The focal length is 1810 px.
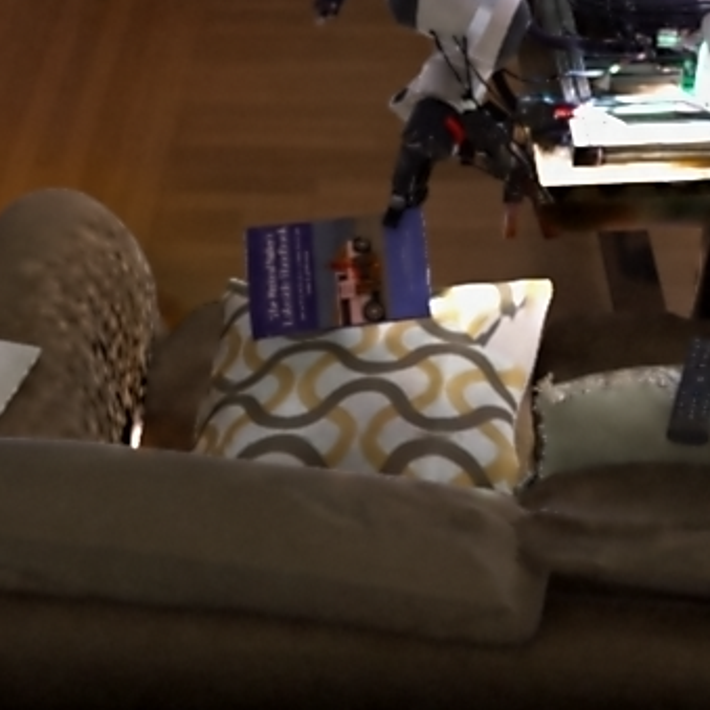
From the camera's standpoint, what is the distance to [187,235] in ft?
12.168

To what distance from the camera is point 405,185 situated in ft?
7.727

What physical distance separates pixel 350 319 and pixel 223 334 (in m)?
0.231

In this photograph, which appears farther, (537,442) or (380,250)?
(537,442)

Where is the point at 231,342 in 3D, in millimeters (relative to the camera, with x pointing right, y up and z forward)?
(-166, 17, 2442)

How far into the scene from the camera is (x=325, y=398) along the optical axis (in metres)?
2.295

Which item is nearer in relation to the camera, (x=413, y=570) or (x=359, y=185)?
(x=413, y=570)

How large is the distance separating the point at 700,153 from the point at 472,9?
1.444 ft

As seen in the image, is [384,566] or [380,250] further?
[380,250]

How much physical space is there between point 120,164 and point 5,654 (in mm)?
2109

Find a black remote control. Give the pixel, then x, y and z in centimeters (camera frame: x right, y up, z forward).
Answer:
(696,382), at (37.9, -3.1, 204.0)

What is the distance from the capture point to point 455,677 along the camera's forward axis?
1.888 m

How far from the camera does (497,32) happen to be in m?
2.341

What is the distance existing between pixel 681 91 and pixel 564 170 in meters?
0.202

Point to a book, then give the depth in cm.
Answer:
[375,260], 235.2 cm

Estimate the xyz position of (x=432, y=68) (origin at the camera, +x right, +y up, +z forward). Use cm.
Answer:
(10.0, 37.3, 241.9)

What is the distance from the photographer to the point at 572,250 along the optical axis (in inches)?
143.50

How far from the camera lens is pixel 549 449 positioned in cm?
213.1

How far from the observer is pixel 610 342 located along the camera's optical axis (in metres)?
2.672
